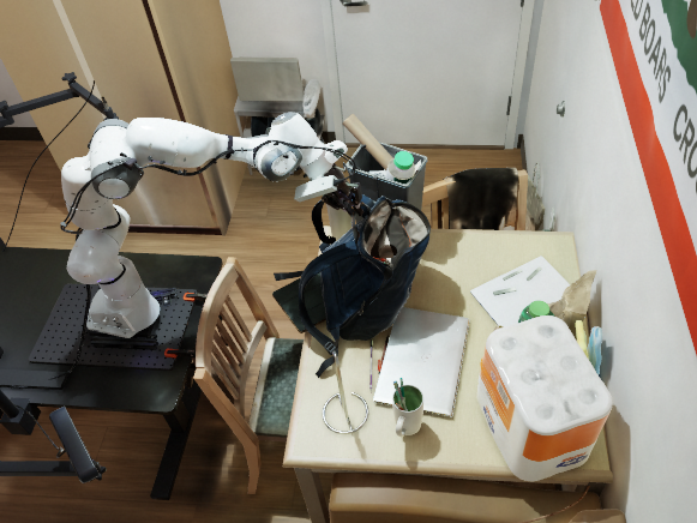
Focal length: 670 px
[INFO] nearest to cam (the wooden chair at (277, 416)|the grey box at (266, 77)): wooden chair
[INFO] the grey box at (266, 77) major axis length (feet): 1.1
